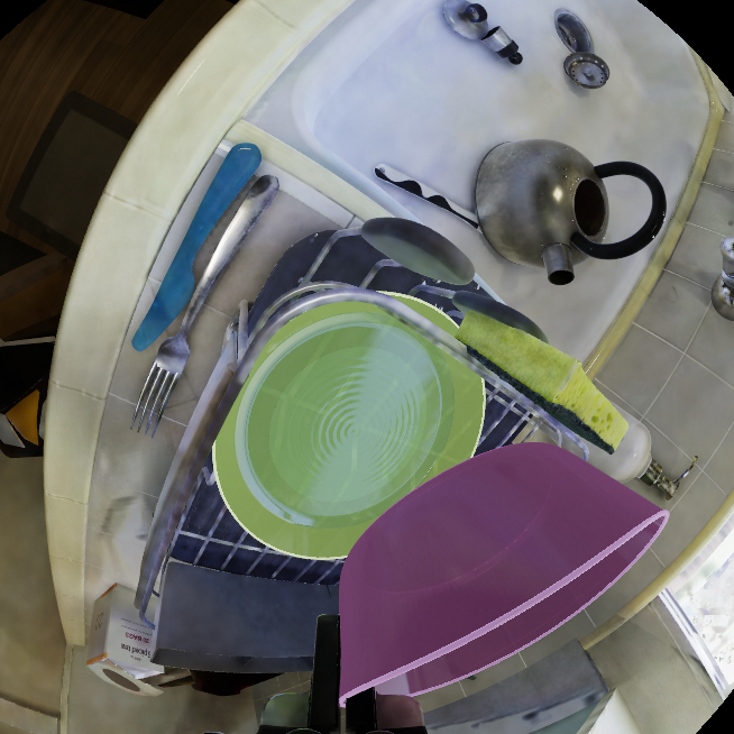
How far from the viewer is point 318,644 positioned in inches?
2.70

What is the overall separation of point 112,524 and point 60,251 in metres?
1.078

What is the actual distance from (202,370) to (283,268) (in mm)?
108

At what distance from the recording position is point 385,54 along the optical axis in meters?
0.294

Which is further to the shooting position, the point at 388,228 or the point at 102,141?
the point at 102,141

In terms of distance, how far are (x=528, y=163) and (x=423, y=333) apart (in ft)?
1.013

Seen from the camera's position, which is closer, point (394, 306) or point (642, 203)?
point (394, 306)

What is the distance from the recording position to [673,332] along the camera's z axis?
330mm

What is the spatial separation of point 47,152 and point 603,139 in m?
1.521

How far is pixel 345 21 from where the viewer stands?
165 millimetres

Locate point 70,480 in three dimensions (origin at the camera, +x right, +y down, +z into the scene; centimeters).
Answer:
(-30.4, 11.2, 23.7)

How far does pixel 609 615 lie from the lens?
24.7cm

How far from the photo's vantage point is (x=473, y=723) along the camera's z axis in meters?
0.265

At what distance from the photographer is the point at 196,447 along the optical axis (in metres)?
0.137

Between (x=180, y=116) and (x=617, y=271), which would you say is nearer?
(x=180, y=116)

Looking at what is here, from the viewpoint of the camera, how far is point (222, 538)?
328mm

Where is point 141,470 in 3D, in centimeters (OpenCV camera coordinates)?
(-22.1, 9.9, 27.0)
